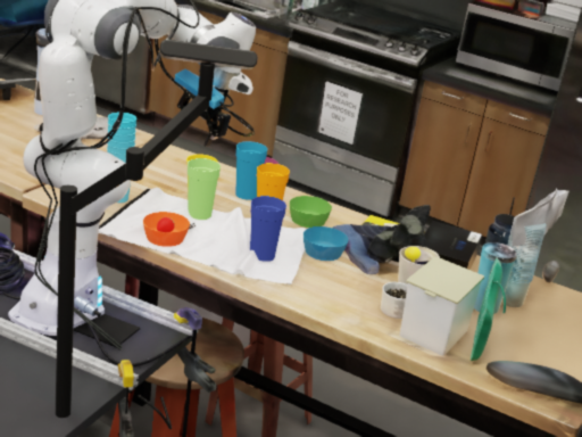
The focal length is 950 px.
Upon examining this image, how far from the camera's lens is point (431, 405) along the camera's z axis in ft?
7.051

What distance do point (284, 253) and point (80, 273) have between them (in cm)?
57.6

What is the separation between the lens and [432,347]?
2.150 metres

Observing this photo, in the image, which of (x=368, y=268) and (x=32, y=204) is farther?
(x=32, y=204)

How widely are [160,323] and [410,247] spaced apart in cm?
62.9

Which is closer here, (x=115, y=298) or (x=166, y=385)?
(x=115, y=298)

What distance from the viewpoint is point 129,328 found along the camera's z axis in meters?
2.171

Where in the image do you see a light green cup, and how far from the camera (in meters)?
(198,174), 2.525 meters

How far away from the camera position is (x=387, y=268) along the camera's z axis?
248.7 centimetres

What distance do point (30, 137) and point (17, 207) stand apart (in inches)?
14.45

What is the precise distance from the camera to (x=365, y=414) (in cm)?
358.8

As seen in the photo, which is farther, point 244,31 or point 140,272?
point 140,272

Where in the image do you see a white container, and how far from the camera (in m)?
(437, 319), 2.120 m

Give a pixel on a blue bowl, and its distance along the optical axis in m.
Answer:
[316,240], 2.552 m

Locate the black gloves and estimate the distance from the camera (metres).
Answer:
(400, 239), 2.465 metres

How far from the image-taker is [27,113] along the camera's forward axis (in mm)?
3147

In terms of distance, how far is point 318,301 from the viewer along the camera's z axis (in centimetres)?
229.2

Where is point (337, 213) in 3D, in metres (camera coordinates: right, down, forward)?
(0.133, -0.015, 2.749)

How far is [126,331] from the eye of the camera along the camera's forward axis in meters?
2.157

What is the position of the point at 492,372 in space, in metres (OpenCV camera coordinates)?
(0.439, 0.335, 2.075)

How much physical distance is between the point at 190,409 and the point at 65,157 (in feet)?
3.782
